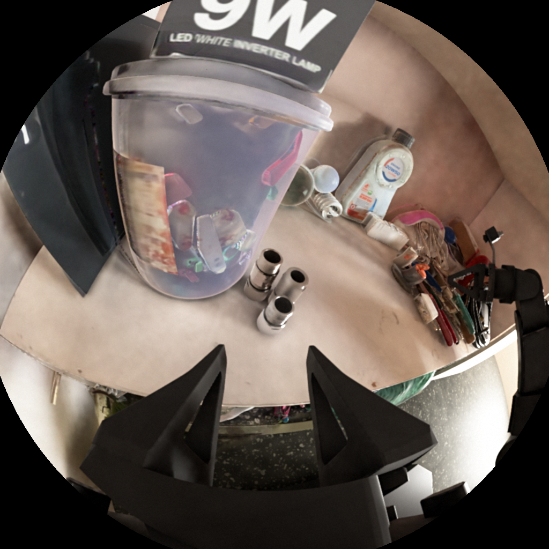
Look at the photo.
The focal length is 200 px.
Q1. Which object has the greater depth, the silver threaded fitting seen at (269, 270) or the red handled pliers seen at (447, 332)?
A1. The red handled pliers

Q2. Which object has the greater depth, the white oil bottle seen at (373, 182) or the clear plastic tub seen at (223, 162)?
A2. The white oil bottle

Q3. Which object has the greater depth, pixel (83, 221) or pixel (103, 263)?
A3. Pixel (103, 263)

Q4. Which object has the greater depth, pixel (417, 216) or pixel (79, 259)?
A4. Pixel (417, 216)

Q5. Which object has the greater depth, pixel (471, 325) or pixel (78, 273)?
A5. Pixel (471, 325)

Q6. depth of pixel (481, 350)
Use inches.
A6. 17.2 inches

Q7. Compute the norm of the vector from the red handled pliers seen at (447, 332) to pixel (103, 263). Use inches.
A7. 22.4 inches

